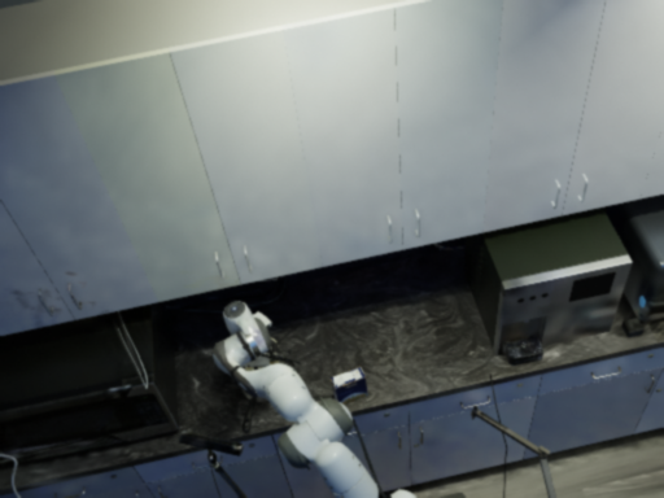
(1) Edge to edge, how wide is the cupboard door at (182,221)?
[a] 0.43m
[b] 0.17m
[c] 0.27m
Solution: c
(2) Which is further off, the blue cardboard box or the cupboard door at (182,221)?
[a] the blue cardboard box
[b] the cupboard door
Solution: a
